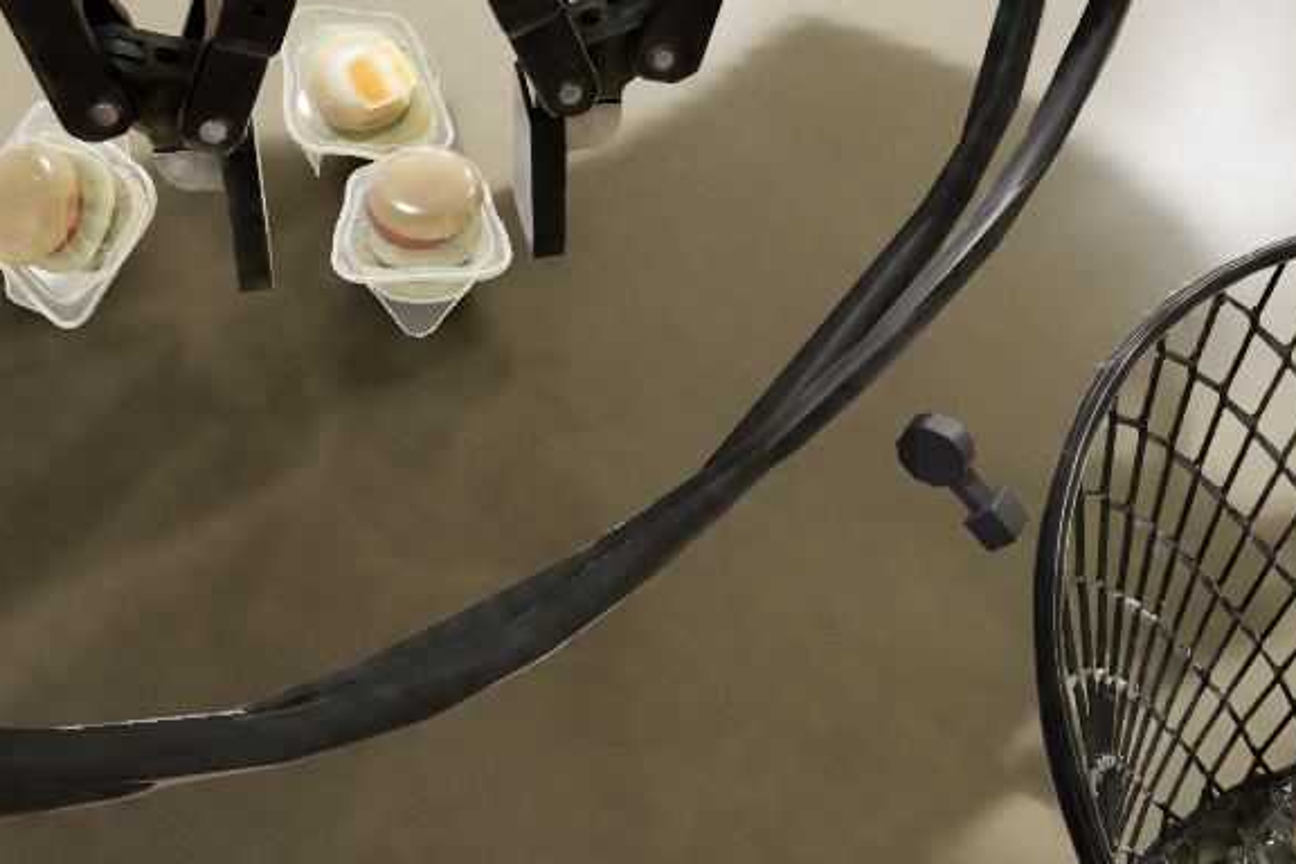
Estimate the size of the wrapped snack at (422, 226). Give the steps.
Actual size: about 3.5 cm
Edges: (353, 285), (483, 176)
Apparent size = sqrt((483 - 353)^2 + (285 - 176)^2) = 170 px
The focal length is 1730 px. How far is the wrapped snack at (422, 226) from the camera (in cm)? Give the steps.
Depth = focal length * actual size / apparent size = 1730 * 3.5 / 170 = 35.6 cm
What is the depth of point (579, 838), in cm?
27.8
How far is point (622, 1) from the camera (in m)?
0.341
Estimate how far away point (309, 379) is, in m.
0.353
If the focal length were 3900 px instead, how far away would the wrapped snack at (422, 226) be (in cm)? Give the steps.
Depth = focal length * actual size / apparent size = 3900 * 3.5 / 170 = 80.3 cm
